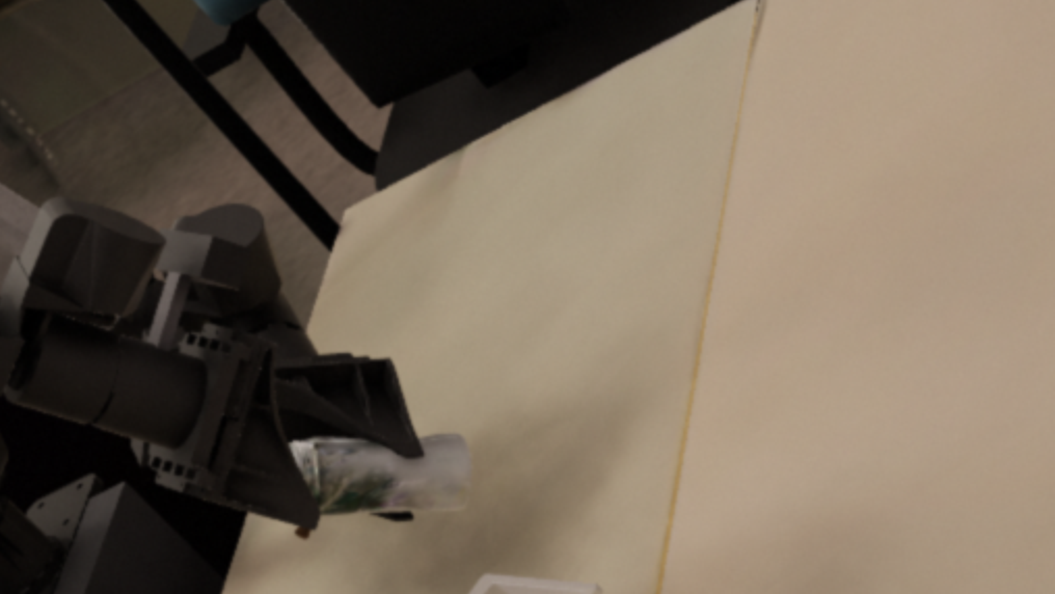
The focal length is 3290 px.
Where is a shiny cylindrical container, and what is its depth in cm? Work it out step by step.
Pixel: (441, 476)
Opposite edges: (379, 444), (381, 512)
Apparent size = √((381 - 379)² + (512 - 444)²) = 68 px
Real size ≈ 4.4 cm
Distance = focal length · real size / apparent size = 3290 · 4.4 / 68 = 212.9 cm
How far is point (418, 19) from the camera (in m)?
3.142
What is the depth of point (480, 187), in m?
2.539
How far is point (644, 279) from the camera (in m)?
2.275
